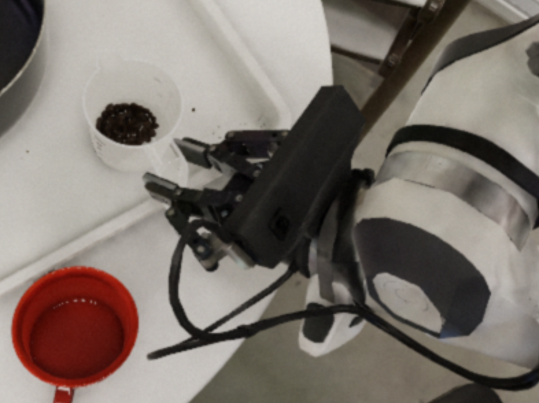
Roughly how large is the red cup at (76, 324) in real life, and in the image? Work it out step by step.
True span ≈ 9.2 cm
Endpoints: (31, 373), (119, 279)
Span in the image = √((119 − 31)² + (373 − 279)²) = 129 px
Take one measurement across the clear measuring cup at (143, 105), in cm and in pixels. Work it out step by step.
True span ≈ 10.2 cm
Endpoints: (125, 171), (155, 63)
Span in the image = √((155 − 125)² + (171 − 63)²) = 112 px
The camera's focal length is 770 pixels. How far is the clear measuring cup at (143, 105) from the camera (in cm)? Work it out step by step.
Depth = focal length × true span ÷ span in the image = 770 × 10.2 ÷ 112 = 70.1 cm
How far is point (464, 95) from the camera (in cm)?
44.7
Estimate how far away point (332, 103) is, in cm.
51.9
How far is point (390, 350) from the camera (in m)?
1.515
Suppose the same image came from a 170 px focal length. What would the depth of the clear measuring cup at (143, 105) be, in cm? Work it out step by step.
Depth = focal length × true span ÷ span in the image = 170 × 10.2 ÷ 112 = 15.5 cm
